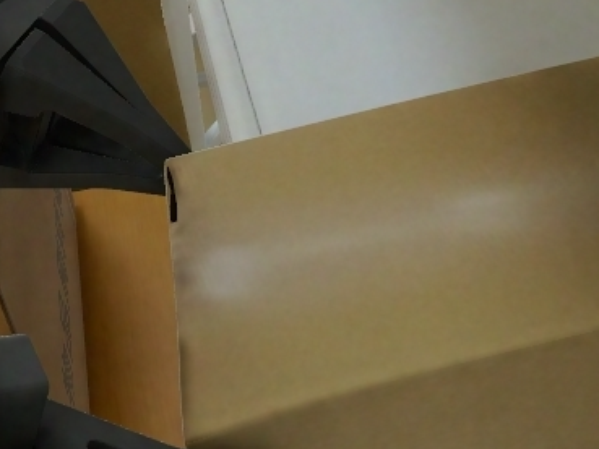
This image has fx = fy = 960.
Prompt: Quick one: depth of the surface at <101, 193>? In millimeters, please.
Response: roughly 878 millimetres

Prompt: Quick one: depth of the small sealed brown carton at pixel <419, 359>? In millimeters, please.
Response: roughly 267 millimetres

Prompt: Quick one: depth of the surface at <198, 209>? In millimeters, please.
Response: roughly 319 millimetres

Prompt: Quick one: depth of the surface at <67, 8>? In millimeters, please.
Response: roughly 327 millimetres

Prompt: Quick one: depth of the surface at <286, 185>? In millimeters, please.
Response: roughly 319 millimetres

